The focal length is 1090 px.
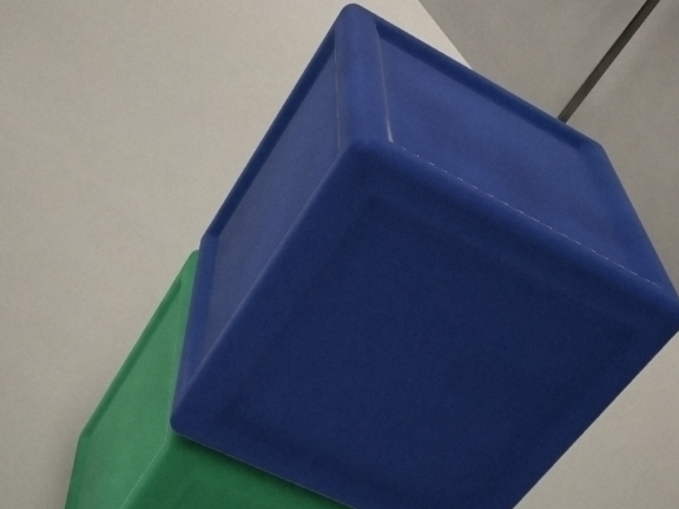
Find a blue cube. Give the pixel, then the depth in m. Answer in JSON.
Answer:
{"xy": [441, 349], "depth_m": 0.151}

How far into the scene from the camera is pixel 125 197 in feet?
1.02

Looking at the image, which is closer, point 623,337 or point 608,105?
point 623,337

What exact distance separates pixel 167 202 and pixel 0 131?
0.05 metres

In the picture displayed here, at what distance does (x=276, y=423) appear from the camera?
0.517 feet

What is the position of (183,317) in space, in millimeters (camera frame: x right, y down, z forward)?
(-27, 11, 185)

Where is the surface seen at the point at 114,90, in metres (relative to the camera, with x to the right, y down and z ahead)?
(-0.074, -0.054, 0.358)

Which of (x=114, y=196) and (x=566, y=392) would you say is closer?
(x=566, y=392)

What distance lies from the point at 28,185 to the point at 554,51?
34.9cm

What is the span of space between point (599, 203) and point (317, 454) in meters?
0.06

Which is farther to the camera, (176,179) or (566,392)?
(176,179)

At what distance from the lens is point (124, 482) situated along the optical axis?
0.18 metres

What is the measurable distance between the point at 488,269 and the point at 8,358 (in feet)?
0.42

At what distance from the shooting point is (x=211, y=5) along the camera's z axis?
1.534ft

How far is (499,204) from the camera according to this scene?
0.14m

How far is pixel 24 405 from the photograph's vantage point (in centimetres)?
22.6

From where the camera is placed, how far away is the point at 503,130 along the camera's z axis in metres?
0.17

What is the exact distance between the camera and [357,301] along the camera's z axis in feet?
0.48
